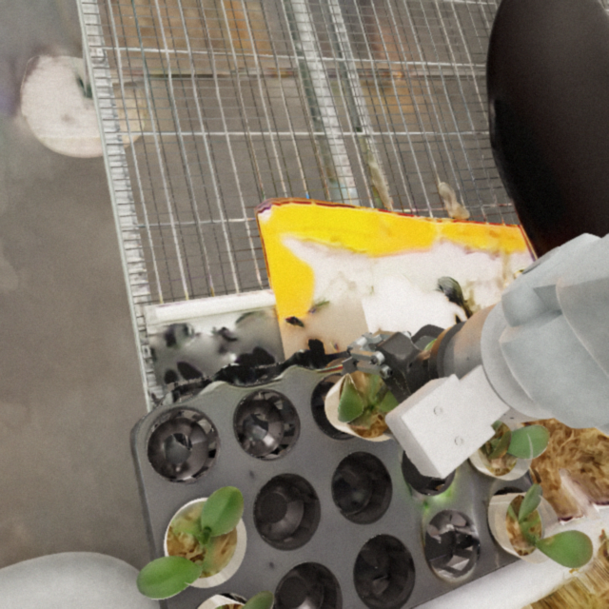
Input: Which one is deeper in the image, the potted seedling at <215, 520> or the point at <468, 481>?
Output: point at <468, 481>
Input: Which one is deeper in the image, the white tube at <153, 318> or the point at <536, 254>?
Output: point at <536, 254>
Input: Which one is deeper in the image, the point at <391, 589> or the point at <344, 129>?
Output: point at <344, 129>
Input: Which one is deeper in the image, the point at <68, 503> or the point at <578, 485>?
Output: point at <68, 503>
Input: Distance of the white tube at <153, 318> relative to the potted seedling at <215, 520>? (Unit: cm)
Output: 25.2
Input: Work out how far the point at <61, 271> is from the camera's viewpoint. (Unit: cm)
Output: 124.4
